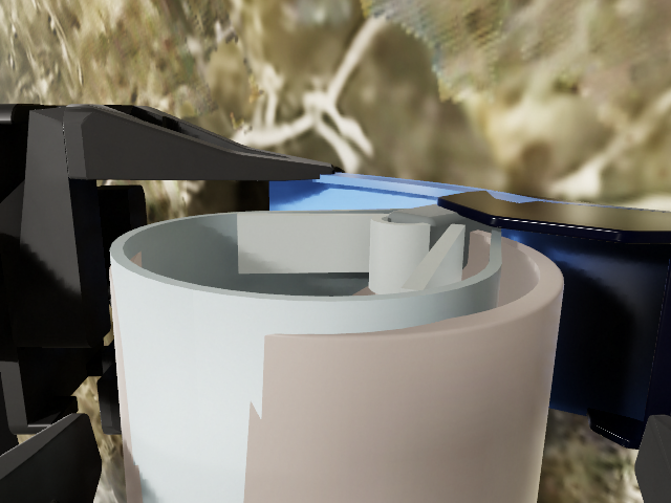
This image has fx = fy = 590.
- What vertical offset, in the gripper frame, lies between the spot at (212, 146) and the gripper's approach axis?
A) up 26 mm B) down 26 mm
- A)
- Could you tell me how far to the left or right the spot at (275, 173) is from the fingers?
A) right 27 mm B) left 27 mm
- B)
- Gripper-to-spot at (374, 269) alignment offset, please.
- right 2 mm, up 17 mm
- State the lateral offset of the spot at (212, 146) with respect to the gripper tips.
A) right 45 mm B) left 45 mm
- B)
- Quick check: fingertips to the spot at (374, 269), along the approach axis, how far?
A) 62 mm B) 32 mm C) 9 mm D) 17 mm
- B)
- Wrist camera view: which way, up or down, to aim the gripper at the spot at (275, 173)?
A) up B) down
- A)
